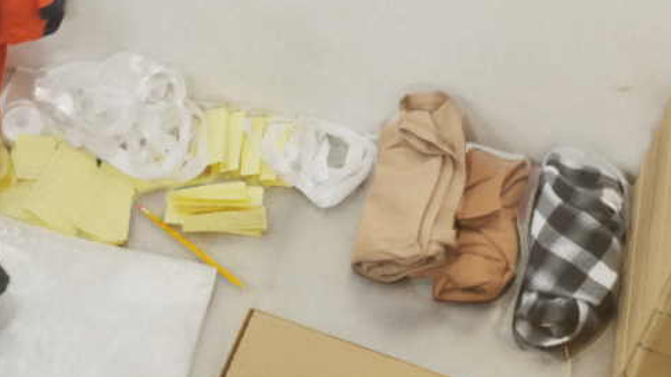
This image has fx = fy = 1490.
(1) What's the range from the camera to the spot at pixel 570,336? Answer in m.
Solution: 1.89
(2) What's the range from the camera to the beige folded clothing at 408,232? Answer in m.
Solution: 1.89
(3) What's the range from the camera to the spot at pixel 398,147? Answer in m.
Solution: 1.97
(4) What's the range from the camera to the spot at pixel 4,343? Answer in m.
Solution: 1.86
(5) What's the range from the camera to the spot at pixel 39,140? Answer in m.
Solution: 2.00
(6) What's the range from the camera to the spot at pixel 142,183? Answer in m.
Solution: 2.00
